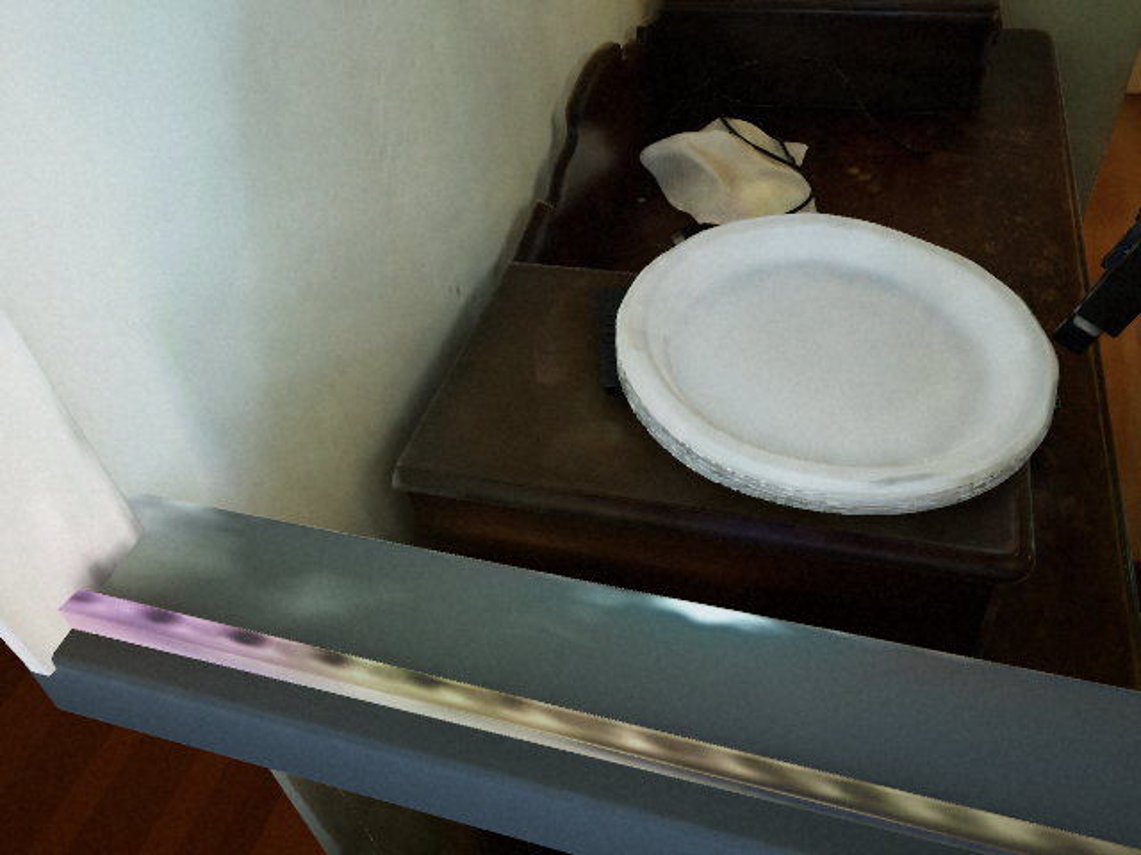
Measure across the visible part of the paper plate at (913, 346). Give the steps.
Actual span ≈ 25.6 cm
Edge pixels: (617, 317), (1057, 397)
Apparent span = √((1057 - 617)² + (397 - 317)²) = 447 px
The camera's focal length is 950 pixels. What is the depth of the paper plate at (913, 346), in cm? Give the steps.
Depth = focal length × actual span / apparent span = 950 × 25.6 / 447 = 54.4 cm
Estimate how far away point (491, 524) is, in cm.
61.7
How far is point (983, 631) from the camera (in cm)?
56.4
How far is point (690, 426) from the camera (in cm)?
51.9
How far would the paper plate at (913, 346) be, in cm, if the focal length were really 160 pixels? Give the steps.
Depth = focal length × actual span / apparent span = 160 × 25.6 / 447 = 9.2 cm
